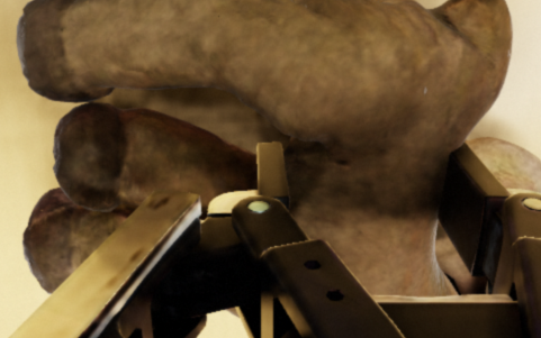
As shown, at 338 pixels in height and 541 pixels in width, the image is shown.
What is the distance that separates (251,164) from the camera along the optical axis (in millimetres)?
185

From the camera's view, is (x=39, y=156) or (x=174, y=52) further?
(x=39, y=156)

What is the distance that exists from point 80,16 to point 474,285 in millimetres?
158

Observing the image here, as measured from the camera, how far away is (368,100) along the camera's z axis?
137 millimetres

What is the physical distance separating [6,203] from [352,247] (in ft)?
0.422

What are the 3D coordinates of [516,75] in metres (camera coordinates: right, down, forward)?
(0.085, -0.032, 0.204)

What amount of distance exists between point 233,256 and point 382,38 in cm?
6.2

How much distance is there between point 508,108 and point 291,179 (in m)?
0.095

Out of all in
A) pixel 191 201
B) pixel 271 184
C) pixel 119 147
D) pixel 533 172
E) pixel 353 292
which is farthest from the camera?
pixel 533 172

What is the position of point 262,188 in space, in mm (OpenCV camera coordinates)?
(-2, 5, 139)

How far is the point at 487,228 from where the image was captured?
138 millimetres

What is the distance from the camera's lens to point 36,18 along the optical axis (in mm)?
143

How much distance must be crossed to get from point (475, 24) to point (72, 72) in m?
0.102

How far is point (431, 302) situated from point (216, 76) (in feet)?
0.240

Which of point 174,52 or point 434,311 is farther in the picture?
point 174,52

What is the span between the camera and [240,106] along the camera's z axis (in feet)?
0.656

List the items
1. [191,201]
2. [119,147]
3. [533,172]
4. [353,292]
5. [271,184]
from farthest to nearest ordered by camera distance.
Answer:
[533,172], [119,147], [271,184], [191,201], [353,292]

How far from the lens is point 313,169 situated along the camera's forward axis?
0.157m

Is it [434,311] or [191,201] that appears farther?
[191,201]

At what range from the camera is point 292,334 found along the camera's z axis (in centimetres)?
9.2

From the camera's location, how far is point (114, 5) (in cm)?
13.8

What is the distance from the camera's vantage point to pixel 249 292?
12.7 centimetres

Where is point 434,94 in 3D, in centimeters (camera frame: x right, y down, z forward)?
(4.1, -1.9, 14.7)
